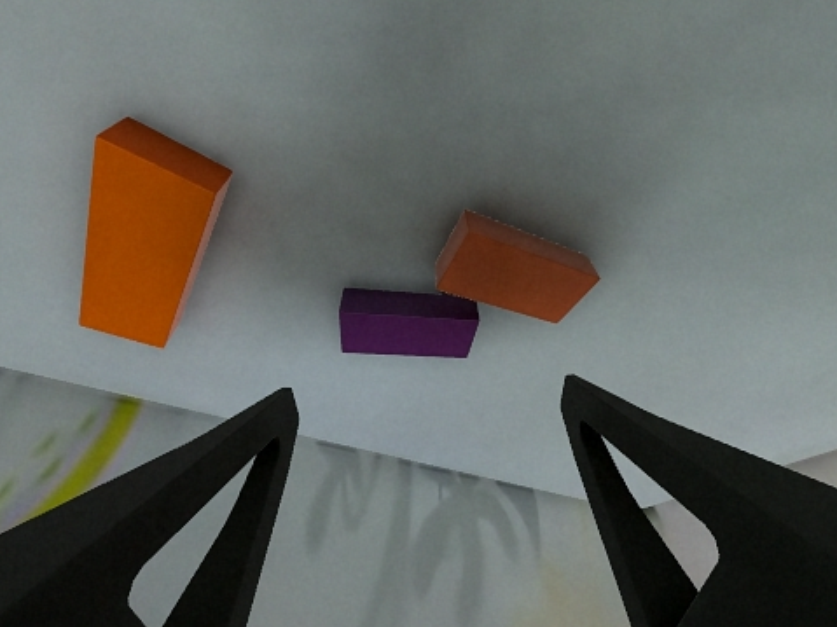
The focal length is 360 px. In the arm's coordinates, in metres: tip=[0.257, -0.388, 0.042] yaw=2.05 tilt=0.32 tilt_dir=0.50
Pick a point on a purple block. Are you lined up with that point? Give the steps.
Purple block: at (366, 310)
Spot straight below the gripper: (427, 282)
Gap right in the picture ≈ -0.025 m
Gap up in the picture ≈ -0.002 m
Picture right, in the arm's axes = (cos(yaw), sin(yaw)) = (cos(2.05), sin(2.05)) = (-0.461, 0.887)
Picture up, in the arm's axes = (-sin(yaw), cos(yaw)) = (-0.887, -0.461)
Move = gap right · picture right + gap up · picture up = -0.025 · (-0.461, 0.887) + (-0.002) · (-0.887, -0.461) = (0.013, -0.021) m
Target = tip + move = (0.257, -0.388) + (0.013, -0.021) = (0.270, -0.409) m
Distance to move = √(0.013² + (-0.021)²) = 0.025 m
Lined up (within 0.02 m)? 0.025 ≥ 0.02, so no
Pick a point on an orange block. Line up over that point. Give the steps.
Orange block: at (154, 247)
Spot straight below the gripper: (427, 282)
Gap right in the picture ≈ -0.086 m
Gap up in the picture ≈ 0.032 m
Picture right, in the arm's axes = (cos(yaw), sin(yaw)) = (cos(2.05), sin(2.05)) = (-0.461, 0.887)
Picture up, in the arm's axes = (-sin(yaw), cos(yaw)) = (-0.887, -0.461)
Move = gap right · picture right + gap up · picture up = -0.086 · (-0.461, 0.887) + 0.032 · (-0.887, -0.461) = (0.011, -0.091) m
Target = tip + move = (0.257, -0.388) + (0.011, -0.091) = (0.268, -0.479) m
Distance to move = √(0.011² + (-0.091)²) = 0.092 m
Lined up before moving (within 0.02 m)? 0.092 ≥ 0.02, so no
